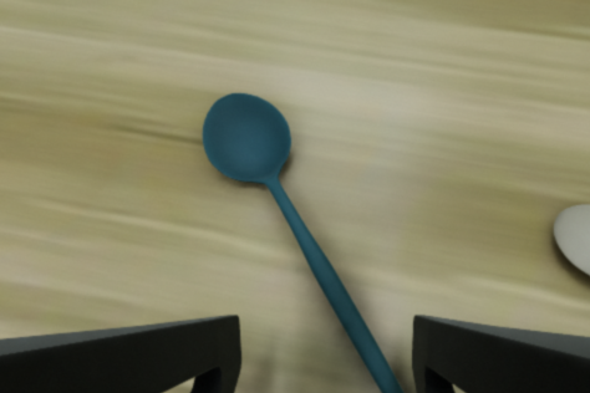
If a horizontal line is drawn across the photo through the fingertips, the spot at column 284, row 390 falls below it.
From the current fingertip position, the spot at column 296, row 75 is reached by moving 2.3 cm left, 9.1 cm up and 13.4 cm forward.
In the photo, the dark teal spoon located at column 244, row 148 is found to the left of the gripper.
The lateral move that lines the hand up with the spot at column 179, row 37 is 9.6 cm left.
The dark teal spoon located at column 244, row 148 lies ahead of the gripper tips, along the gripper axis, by 9.8 cm.
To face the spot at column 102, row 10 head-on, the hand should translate 15.0 cm left and 13.7 cm up.
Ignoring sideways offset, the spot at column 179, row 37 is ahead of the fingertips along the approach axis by 15.3 cm.
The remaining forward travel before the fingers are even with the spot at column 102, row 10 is 16.9 cm.
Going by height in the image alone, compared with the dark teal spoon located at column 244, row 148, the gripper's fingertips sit lower.
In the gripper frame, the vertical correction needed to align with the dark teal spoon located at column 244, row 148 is 5.0 cm up.
